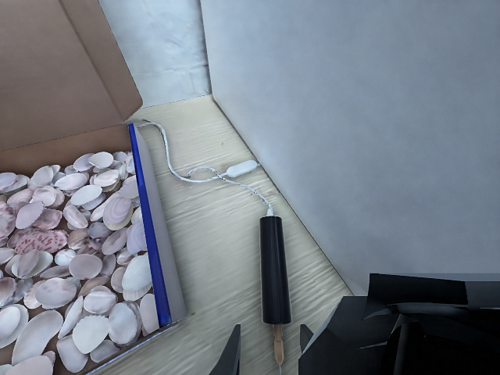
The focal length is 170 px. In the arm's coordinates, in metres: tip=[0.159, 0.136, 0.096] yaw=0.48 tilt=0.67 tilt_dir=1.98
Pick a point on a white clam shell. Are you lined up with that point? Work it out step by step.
White clam shell: at (98, 161)
Spot straight below the gripper: (262, 323)
Gap right in the image ≈ -0.191 m
Gap up in the image ≈ 0.155 m
Image right, in the arm's axes = (cos(yaw), sin(yaw)) = (cos(0.48), sin(0.48)) = (0.887, 0.462)
Image up, in the arm's axes = (-sin(yaw), cos(yaw)) = (-0.462, 0.887)
Move = gap right × image right + gap up × image up = -0.191 × (0.887, 0.462) + 0.155 × (-0.462, 0.887) = (-0.241, 0.049) m
Target = tip + move = (0.159, 0.136) + (-0.241, 0.049) = (-0.082, 0.185) m
Distance to move = √((-0.241)² + 0.049²) = 0.246 m
Lined up (within 0.02 m)? 0.246 ≥ 0.02, so no
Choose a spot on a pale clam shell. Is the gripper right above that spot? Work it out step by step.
Pale clam shell: at (55, 288)
Spot straight below the gripper: (262, 323)
Gap right in the image ≈ -0.163 m
Gap up in the image ≈ 0.024 m
Image right, in the arm's axes = (cos(yaw), sin(yaw)) = (cos(0.48), sin(0.48)) = (0.887, 0.462)
Image up, in the arm's axes = (-sin(yaw), cos(yaw)) = (-0.462, 0.887)
Move = gap right × image right + gap up × image up = -0.163 × (0.887, 0.462) + 0.024 × (-0.462, 0.887) = (-0.156, -0.054) m
Target = tip + move = (0.159, 0.136) + (-0.156, -0.054) = (0.003, 0.082) m
Distance to move = √((-0.156)² + (-0.054)²) = 0.165 m
Lined up (within 0.02 m)? 0.165 ≥ 0.02, so no
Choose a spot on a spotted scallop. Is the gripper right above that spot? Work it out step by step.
Spotted scallop: at (43, 236)
Spot straight below the gripper: (262, 323)
Gap right in the image ≈ -0.203 m
Gap up in the image ≈ 0.066 m
Image right, in the arm's axes = (cos(yaw), sin(yaw)) = (cos(0.48), sin(0.48)) = (0.887, 0.462)
Image up, in the arm's axes = (-sin(yaw), cos(yaw)) = (-0.462, 0.887)
Move = gap right × image right + gap up × image up = -0.203 × (0.887, 0.462) + 0.066 × (-0.462, 0.887) = (-0.211, -0.035) m
Target = tip + move = (0.159, 0.136) + (-0.211, -0.035) = (-0.052, 0.101) m
Distance to move = √((-0.211)² + (-0.035)²) = 0.214 m
Lined up (within 0.02 m)? 0.214 ≥ 0.02, so no
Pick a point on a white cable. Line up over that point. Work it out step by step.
White cable: at (166, 148)
Spot straight below the gripper: (262, 323)
Gap right in the image ≈ -0.124 m
Gap up in the image ≈ 0.187 m
Image right, in the arm's axes = (cos(yaw), sin(yaw)) = (cos(0.48), sin(0.48)) = (0.887, 0.462)
Image up, in the arm's axes = (-sin(yaw), cos(yaw)) = (-0.462, 0.887)
Move = gap right × image right + gap up × image up = -0.124 × (0.887, 0.462) + 0.187 × (-0.462, 0.887) = (-0.196, 0.109) m
Target = tip + move = (0.159, 0.136) + (-0.196, 0.109) = (-0.037, 0.245) m
Distance to move = √((-0.196)² + 0.109²) = 0.224 m
Lined up before moving (within 0.02 m)? 0.224 ≥ 0.02, so no
